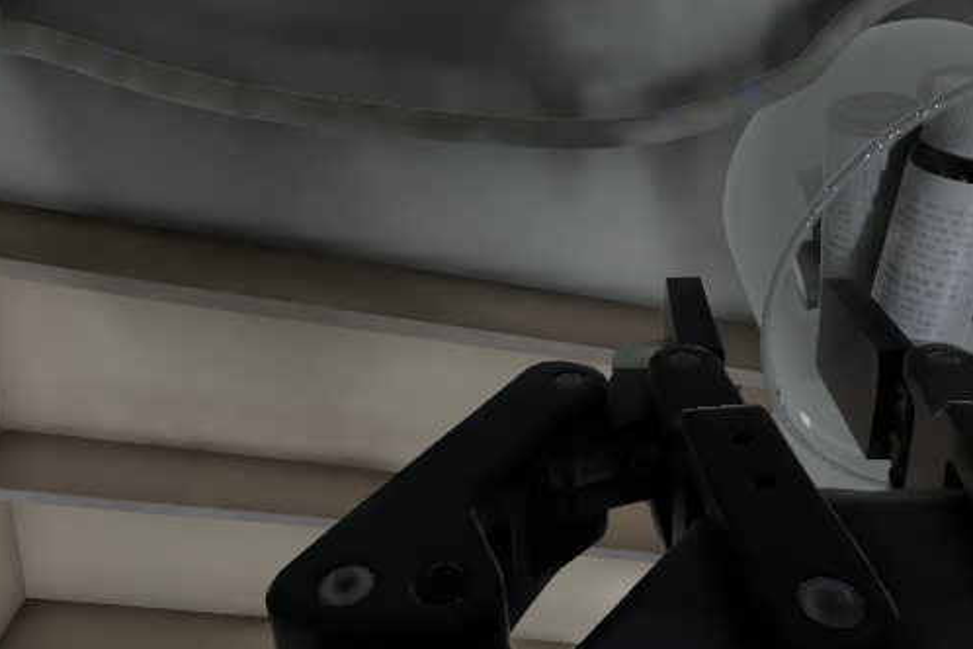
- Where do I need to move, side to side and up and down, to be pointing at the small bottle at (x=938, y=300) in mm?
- 44 mm to the right, 0 mm up
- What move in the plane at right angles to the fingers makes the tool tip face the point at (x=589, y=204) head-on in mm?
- 38 mm to the left, 5 mm up
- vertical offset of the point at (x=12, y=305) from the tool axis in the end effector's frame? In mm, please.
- 24 mm down
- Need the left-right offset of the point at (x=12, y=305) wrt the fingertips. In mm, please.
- 212 mm to the left
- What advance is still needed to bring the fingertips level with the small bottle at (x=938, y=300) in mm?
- about 11 mm
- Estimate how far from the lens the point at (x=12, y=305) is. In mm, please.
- about 240 mm
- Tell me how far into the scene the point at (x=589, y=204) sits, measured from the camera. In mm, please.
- about 240 mm
